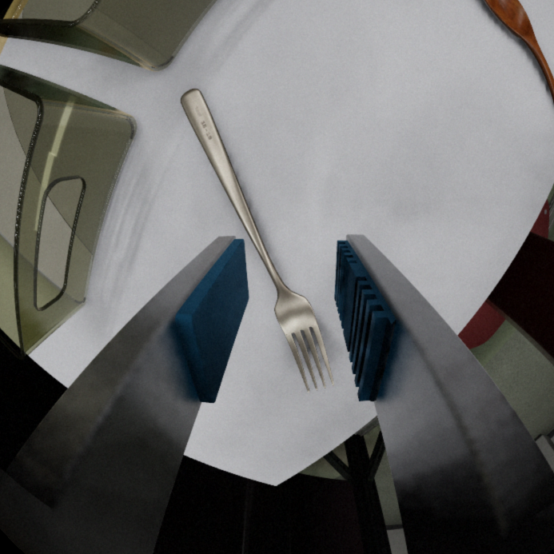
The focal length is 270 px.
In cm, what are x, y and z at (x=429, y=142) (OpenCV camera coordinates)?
(8.8, -7.8, 12.2)

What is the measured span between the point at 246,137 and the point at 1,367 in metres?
1.378

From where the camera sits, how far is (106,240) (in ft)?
0.513

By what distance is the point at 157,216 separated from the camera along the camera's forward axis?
0.149m

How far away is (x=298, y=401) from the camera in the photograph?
0.651 feet

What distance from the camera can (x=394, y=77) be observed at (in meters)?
0.110

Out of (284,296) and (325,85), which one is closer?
(325,85)

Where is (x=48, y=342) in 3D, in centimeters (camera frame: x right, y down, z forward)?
(-24.0, 7.0, 20.0)

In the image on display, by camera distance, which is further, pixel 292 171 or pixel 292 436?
pixel 292 436

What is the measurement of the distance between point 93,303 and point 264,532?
5.216 ft

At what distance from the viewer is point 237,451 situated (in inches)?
9.21

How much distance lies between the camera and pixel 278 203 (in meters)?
0.143

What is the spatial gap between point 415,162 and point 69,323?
11.54 inches

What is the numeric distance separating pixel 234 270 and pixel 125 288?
14.0 centimetres

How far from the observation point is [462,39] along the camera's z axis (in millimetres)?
89

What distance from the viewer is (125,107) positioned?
12.3 cm

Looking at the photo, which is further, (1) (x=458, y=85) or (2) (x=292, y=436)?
(2) (x=292, y=436)
